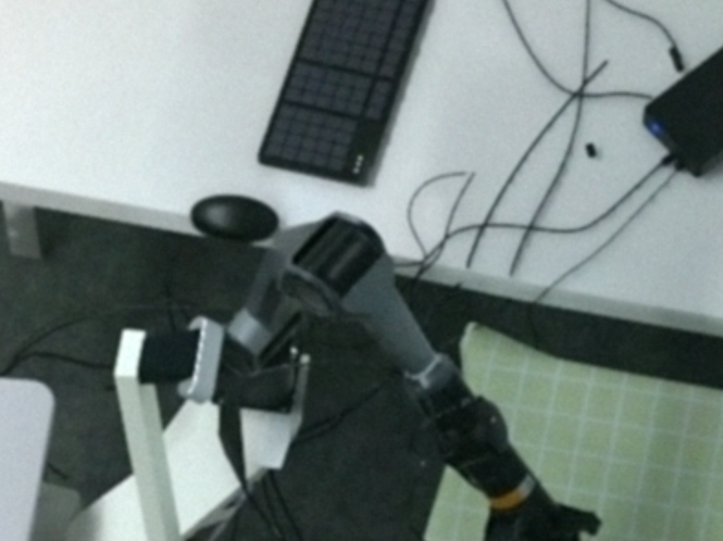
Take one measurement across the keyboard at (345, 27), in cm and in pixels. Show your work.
Actual span ≈ 13.9 cm
Opposite edges: (306, 14), (412, 50)
Apparent span = √((412 − 306)² + (50 − 14)²) = 112 px
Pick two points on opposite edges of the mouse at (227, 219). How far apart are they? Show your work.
Actual span ≈ 10.6 cm
Opposite edges: (190, 219), (280, 219)
Apparent span = 280 − 190 = 90 px
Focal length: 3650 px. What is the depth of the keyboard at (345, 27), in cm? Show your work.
Distance = focal length × actual span ÷ apparent span = 3650 × 13.9 ÷ 112 = 453.0 cm
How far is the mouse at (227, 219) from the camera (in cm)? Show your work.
Distance = focal length × actual span ÷ apparent span = 3650 × 10.6 ÷ 90 = 429.9 cm
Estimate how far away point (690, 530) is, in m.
4.149
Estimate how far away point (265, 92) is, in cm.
439.5
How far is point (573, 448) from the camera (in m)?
4.204
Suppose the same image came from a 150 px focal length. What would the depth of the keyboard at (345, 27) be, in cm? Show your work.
Distance = focal length × actual span ÷ apparent span = 150 × 13.9 ÷ 112 = 18.6 cm
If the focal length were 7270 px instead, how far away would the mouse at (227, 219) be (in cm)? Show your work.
Distance = focal length × actual span ÷ apparent span = 7270 × 10.6 ÷ 90 = 856.2 cm
